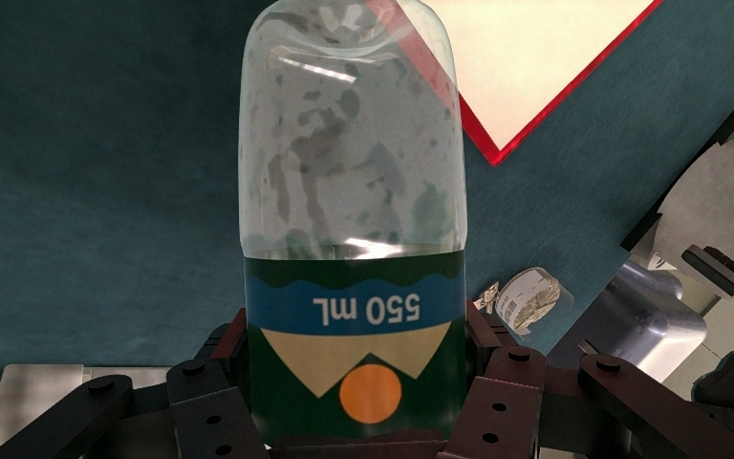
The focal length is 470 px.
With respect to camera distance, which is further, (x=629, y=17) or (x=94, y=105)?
(x=629, y=17)

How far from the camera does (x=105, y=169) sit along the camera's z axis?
0.679ft

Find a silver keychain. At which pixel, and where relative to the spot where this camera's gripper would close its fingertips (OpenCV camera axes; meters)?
(491, 292), offset (0.111, 0.020, 0.249)

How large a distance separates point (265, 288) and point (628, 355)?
651mm

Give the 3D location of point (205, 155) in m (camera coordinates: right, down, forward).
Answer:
(-0.078, -0.036, 0.223)

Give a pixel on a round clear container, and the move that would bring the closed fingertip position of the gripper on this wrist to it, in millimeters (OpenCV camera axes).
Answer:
[528,295], offset (141, 22, 244)

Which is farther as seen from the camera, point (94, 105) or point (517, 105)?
point (517, 105)

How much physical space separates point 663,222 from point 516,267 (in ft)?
0.544

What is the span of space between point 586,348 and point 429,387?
0.240 meters

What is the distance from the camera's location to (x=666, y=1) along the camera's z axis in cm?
30.2

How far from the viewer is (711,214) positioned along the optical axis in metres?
0.415

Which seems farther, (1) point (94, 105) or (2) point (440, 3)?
(2) point (440, 3)

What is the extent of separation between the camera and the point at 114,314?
9.92 inches

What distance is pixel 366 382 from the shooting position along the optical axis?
0.110 m

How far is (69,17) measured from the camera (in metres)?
0.171

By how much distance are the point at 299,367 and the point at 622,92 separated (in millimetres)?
327

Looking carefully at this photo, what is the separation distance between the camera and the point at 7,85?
17.4cm

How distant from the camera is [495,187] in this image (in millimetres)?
333

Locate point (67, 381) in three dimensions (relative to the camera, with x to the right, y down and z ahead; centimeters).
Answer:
(-16.0, 8.1, 24.8)
